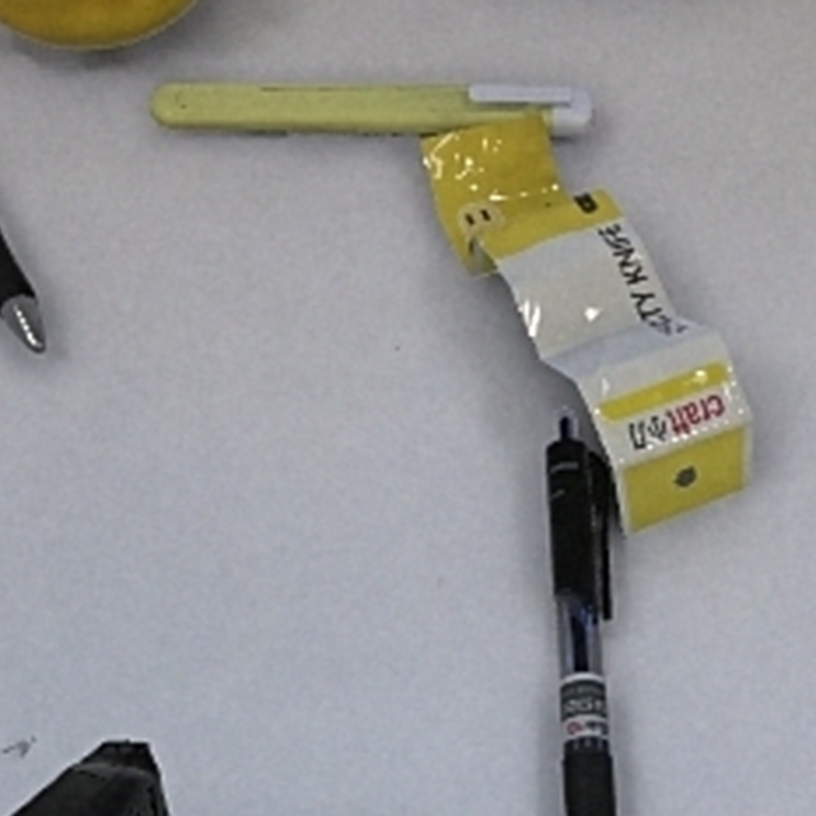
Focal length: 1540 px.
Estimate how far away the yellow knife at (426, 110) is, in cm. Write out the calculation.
Actual size ≈ 12.4 cm
Endpoints: (151, 110), (591, 110)
Size in the image = 591 − 151 = 440 px
Depth = focal length × actual size ÷ size in the image = 1540 × 12.4 ÷ 440 = 43.4 cm
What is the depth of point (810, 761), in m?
0.357
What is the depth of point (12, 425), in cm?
39.0
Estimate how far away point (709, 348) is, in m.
0.373
